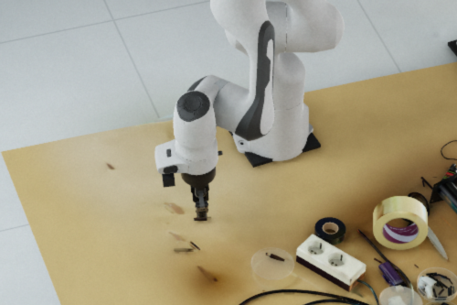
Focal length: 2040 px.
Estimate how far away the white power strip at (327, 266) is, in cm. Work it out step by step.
Actual size: about 6.9 cm
Edges: (322, 277), (338, 249)
Size in the image = sqrt((338 - 322)^2 + (277 - 249)^2) = 32 px
Distance = focal length * actual size / size in the image = 2040 * 6.9 / 32 = 439.9 cm
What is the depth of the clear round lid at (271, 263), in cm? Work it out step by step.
Actual size: about 9.4 cm
Edges: (250, 263), (294, 263)
Size in the image = 294 - 250 = 44 px
Distance = focal length * actual size / size in the image = 2040 * 9.4 / 44 = 435.8 cm
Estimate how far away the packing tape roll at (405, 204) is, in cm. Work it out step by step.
Actual size: about 11.7 cm
Edges: (372, 223), (427, 223)
Size in the image = 427 - 372 = 55 px
Distance = focal length * actual size / size in the image = 2040 * 11.7 / 55 = 434.0 cm
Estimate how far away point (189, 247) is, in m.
4.40
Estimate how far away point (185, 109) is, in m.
4.15
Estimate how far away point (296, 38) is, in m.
4.37
